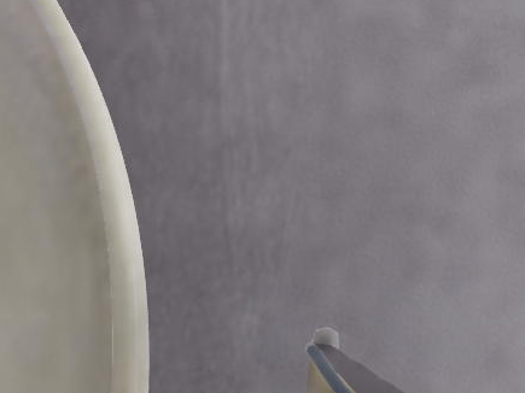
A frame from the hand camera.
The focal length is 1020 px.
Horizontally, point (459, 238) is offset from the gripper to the right.
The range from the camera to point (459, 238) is 0.415 m.
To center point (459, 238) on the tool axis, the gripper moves 0.140 m right and 0.100 m down.
